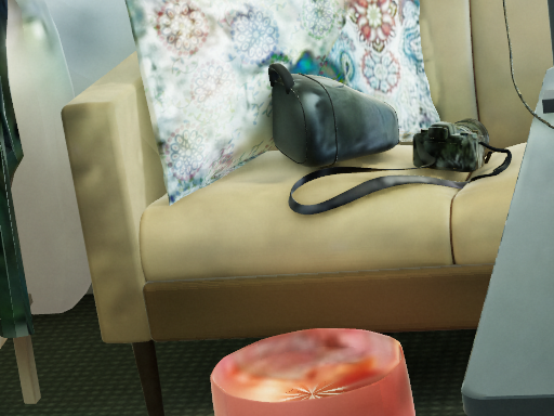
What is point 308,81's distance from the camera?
2.926 m

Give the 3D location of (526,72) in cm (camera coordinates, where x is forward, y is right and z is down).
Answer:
(314.8, 51.3, -27.9)

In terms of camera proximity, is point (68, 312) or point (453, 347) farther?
point (68, 312)

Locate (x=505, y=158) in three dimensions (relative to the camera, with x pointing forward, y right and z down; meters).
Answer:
(2.876, 0.430, -0.093)

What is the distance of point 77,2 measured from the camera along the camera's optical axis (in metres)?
3.617

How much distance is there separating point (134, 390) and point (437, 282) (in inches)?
31.99

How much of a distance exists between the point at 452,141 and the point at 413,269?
0.895 ft

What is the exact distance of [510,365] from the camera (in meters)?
1.401

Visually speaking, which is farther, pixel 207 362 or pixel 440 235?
pixel 207 362

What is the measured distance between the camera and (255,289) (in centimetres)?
285.1

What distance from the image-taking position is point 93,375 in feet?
11.048

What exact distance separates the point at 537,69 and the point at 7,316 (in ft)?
3.886

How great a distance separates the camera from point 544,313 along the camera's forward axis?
150.0 centimetres

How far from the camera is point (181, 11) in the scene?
2.963 m

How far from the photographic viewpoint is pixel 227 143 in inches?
117.18

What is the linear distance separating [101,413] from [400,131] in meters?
0.851

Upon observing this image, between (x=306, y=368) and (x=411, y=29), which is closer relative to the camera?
(x=306, y=368)
